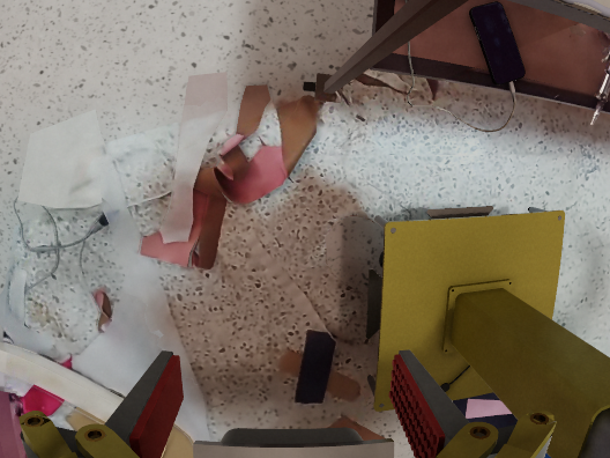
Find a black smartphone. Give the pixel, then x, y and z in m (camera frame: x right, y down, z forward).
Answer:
[485,23], at (0.328, -0.349, 0.645)

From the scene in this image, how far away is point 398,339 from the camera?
99.0cm

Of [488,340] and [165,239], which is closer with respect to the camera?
[488,340]

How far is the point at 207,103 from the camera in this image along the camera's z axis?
3.614 ft

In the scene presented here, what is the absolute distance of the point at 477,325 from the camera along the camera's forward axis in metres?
0.85

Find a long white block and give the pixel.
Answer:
(104, 410)

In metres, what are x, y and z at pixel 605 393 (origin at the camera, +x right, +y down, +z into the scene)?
(0.441, 0.262, 0.496)

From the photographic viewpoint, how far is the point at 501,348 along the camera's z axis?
74.5 cm

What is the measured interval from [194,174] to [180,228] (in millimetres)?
164

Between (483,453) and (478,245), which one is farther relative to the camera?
(478,245)

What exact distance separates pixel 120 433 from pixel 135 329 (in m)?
1.25

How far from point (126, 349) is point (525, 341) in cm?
110.8

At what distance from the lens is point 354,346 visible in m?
1.30

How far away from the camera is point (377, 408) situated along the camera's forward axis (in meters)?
1.03

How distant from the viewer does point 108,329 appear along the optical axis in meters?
1.22

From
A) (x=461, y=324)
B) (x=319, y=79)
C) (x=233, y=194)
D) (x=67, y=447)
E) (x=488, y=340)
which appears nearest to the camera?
(x=67, y=447)

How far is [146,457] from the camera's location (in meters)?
0.11

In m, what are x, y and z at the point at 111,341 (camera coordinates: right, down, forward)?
(-0.602, 0.375, 1.231)

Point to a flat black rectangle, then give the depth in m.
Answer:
[322,349], 1.288 m

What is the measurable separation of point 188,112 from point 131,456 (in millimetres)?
1110
